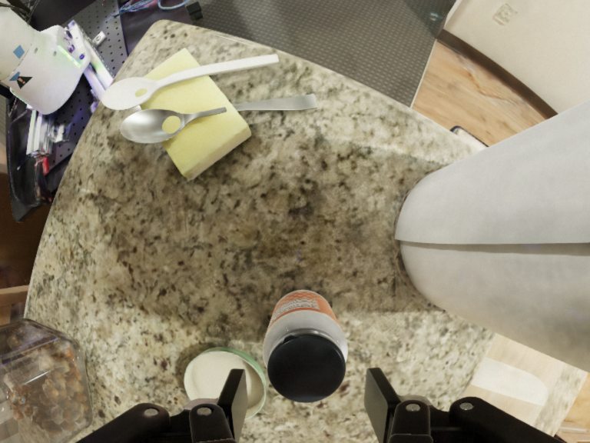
<question>Tell me the distance from the viewpoint to the metal spoon @ 148,126. A rough figure will do. Use a full sentence.</question>
<answer>From the lens, the metal spoon @ 148,126 is about 22 centimeters away.</answer>
<question>Which object, the spot at pixel 106,8 or the yellow sponge @ 233,131, has more distance to the camera? Use a full sentence.</question>
<answer>Of the two, the spot at pixel 106,8 and the yellow sponge @ 233,131, the farther is the spot at pixel 106,8.</answer>
<question>Range to the spot at pixel 21,204? A rough figure will do. Use a full sentence.</question>
<answer>The camera's distance to the spot at pixel 21,204 comes out to 48 centimeters.</answer>
